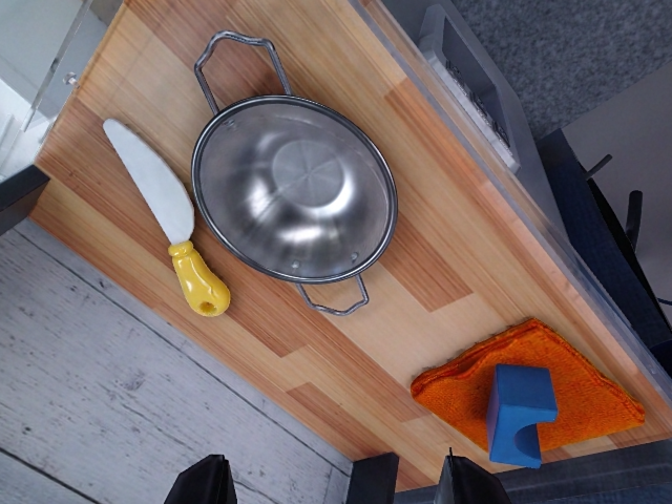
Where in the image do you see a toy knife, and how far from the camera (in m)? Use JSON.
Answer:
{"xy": [206, 294], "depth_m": 0.268}

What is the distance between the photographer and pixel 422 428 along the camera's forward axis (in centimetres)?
33.6

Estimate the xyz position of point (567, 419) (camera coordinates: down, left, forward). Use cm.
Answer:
(10.7, -14.8, 27.6)

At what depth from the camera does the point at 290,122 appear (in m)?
0.20

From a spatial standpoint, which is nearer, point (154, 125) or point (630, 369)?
point (154, 125)

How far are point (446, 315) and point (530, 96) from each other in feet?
2.03

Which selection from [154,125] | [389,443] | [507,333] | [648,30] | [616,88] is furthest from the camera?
[616,88]

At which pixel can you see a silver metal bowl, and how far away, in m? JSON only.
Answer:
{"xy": [280, 181], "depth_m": 0.225}

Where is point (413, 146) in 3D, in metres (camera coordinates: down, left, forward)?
(-0.049, -0.036, 0.200)

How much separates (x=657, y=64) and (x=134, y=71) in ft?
2.54

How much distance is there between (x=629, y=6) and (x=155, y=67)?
2.362 ft

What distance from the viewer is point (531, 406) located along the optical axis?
0.762 ft

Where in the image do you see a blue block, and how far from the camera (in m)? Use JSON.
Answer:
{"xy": [517, 404], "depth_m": 0.234}

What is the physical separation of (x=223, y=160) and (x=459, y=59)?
1.091ft

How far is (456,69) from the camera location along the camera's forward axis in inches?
11.82

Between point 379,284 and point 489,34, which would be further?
point 489,34

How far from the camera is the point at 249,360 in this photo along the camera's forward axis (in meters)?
0.33

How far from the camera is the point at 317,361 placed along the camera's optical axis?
31.3cm

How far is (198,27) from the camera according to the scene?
0.19 m

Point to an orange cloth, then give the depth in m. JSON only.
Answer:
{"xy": [579, 404], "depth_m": 0.265}

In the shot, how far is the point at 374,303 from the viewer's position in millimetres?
266
